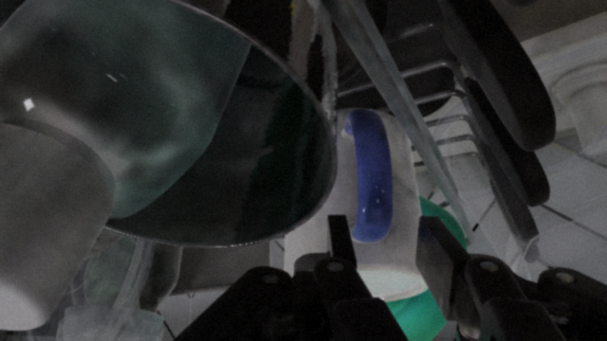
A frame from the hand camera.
To aim at the surface at (531, 46), where should the TCP go, across and up or down? Use millimeters. -> right by 142, up by 69
To aim at the surface at (340, 56), where should the TCP go, across and up or down? Use millimeters. -> left by 13, up by 68
The surface at (319, 225) is to the right of the end effector, true? (Y/N) -> N
